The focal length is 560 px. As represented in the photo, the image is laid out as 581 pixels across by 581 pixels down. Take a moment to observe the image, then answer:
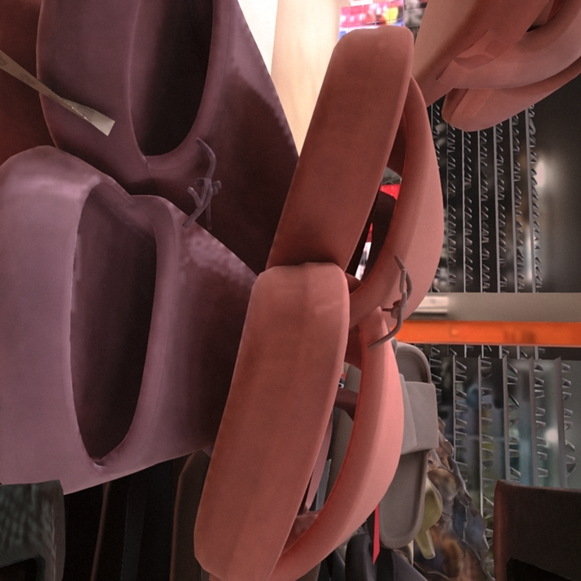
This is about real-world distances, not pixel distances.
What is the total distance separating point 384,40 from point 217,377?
0.12m

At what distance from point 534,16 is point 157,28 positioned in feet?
0.53

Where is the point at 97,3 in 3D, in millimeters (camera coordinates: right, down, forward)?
(-50, -74, 144)

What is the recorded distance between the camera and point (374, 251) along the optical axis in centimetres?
38.2

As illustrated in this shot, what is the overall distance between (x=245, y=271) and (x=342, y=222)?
0.08m

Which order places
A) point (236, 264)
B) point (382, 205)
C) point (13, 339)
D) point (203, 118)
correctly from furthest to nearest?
point (382, 205), point (236, 264), point (203, 118), point (13, 339)

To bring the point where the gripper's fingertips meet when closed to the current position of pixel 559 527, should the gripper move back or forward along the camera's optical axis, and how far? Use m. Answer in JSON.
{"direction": "back", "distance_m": 0.021}

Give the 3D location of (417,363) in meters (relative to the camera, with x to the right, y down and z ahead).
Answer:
(0.170, 0.099, 0.752)

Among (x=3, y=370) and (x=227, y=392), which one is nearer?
(x=3, y=370)

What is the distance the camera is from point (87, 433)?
16.4 cm

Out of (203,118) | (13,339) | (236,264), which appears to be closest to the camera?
(13,339)

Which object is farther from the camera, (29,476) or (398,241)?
(398,241)

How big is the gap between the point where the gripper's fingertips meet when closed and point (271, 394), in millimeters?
51

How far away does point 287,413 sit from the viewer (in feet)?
0.42

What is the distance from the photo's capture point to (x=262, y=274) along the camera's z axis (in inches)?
6.58

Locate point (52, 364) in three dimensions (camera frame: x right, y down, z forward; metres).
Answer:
(-0.054, 0.017, 0.126)

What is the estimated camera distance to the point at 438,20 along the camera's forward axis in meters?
0.36

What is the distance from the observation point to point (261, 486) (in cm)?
13.2

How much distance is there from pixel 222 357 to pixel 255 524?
0.07 m

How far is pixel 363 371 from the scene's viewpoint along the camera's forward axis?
7.21 inches

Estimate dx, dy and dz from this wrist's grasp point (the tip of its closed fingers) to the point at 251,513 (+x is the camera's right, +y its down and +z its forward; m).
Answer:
(-0.007, 0.019, 0.053)

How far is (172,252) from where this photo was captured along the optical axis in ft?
0.56

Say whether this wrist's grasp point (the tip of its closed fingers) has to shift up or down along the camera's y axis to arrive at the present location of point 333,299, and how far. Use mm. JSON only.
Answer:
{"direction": "up", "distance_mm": 32}

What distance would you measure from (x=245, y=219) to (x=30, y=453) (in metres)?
0.13

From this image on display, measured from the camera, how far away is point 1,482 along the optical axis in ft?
0.47

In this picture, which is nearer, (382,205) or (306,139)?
(306,139)
